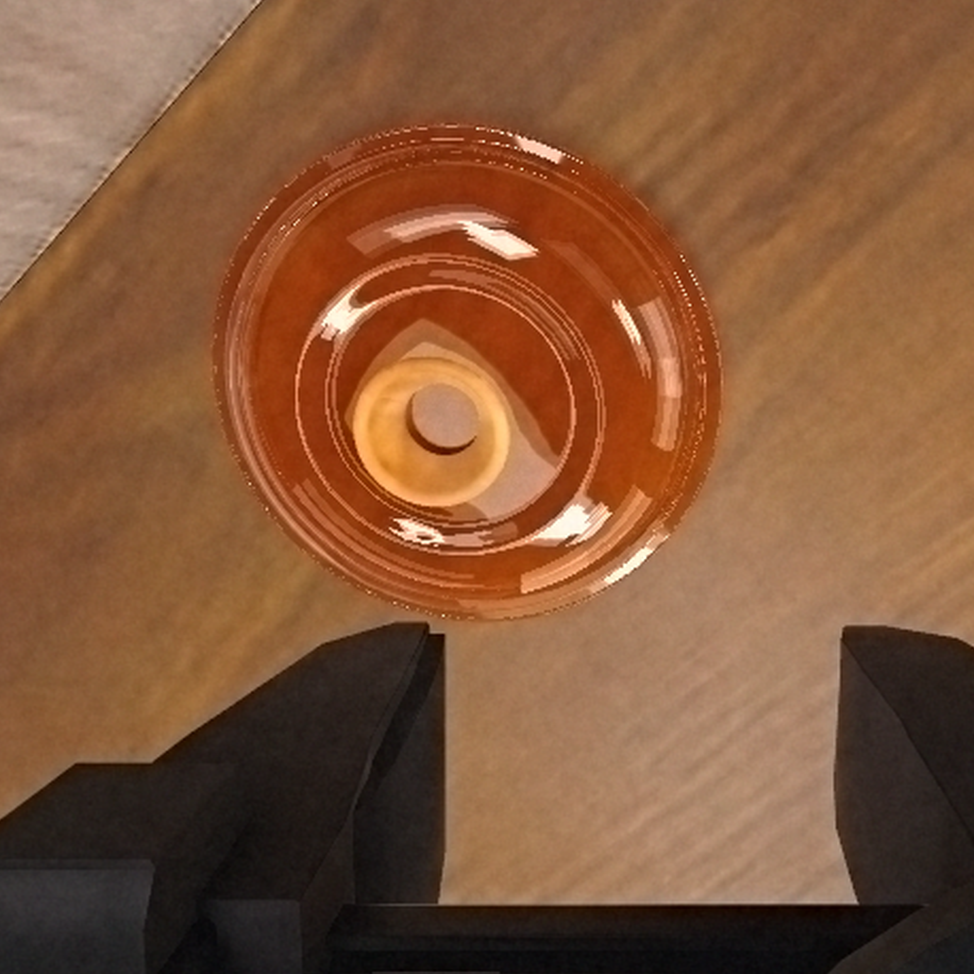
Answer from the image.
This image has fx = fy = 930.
move needed by the fingertips to reach the orange transparent lid, gripper frame
Measure in centimetres.
Move the gripper 2.3 cm to the left, 3.3 cm up and 4.0 cm forward.
Along the line the hand is pointing, how far ahead of the fingertips does the spot at pixel (775,377) lie in centimetres?
6.4 cm from the fingertips.
Say whether I should move up or down, in my camera's view, to point at the spot at pixel (775,377).
Go up to aim at the spot at pixel (775,377).
Must the end effector translate rightward to align with the spot at pixel (775,377)? True or false?
True
